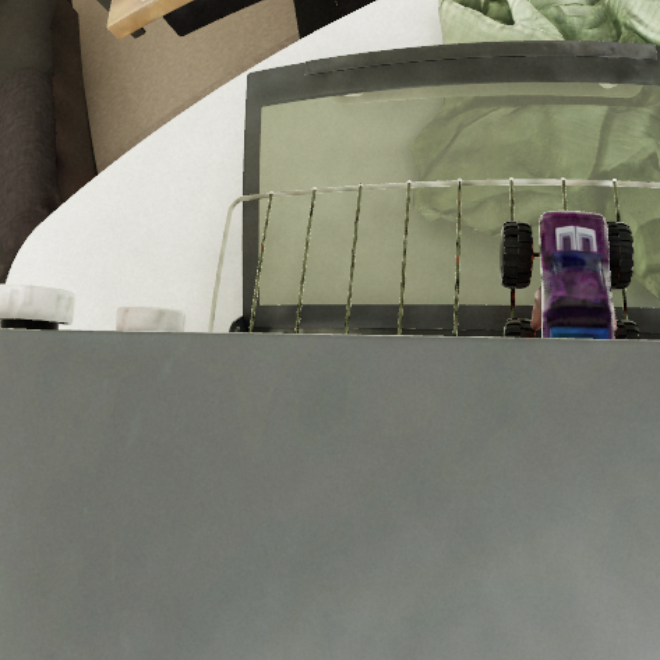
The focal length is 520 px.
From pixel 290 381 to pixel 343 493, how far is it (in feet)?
0.078

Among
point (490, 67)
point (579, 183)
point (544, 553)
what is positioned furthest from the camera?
point (490, 67)

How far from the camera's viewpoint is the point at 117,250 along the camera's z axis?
40.2 centimetres

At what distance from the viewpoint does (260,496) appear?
9.9cm

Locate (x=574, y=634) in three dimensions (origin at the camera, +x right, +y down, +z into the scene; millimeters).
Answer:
(42, 54, 74)

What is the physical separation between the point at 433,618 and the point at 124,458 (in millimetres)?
76

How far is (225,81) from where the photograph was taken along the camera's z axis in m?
1.411

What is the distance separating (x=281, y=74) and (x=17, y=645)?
30.7 cm

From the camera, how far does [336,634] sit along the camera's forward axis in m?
0.088

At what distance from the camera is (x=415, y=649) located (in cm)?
8.3

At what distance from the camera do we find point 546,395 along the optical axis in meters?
0.084

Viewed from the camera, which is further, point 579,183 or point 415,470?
point 579,183

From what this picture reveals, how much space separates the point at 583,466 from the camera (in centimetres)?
8.0

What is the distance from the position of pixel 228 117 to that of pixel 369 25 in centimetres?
13.5

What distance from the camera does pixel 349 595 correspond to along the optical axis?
89mm

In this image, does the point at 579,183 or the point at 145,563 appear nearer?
the point at 145,563

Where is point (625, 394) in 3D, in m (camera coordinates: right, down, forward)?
(0.051, 0.011, 0.079)
